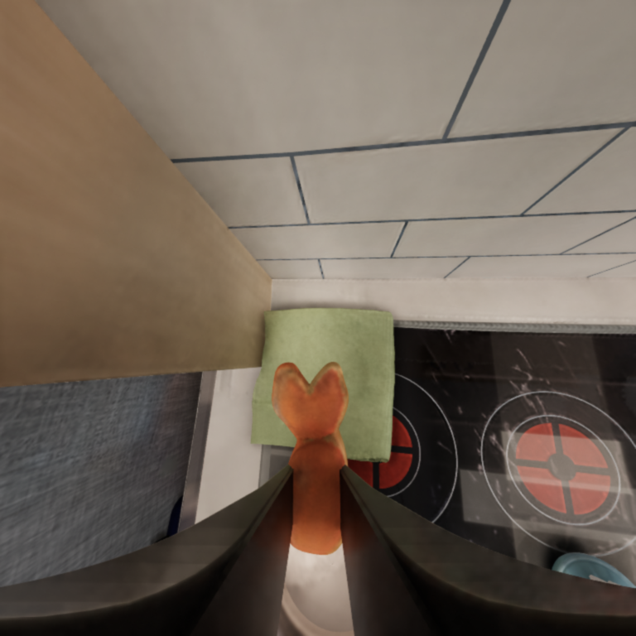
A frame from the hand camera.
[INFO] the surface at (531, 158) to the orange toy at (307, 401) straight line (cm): 11.8
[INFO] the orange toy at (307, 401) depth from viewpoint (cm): 8.5
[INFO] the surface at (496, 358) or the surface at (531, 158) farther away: surface at (496, 358)
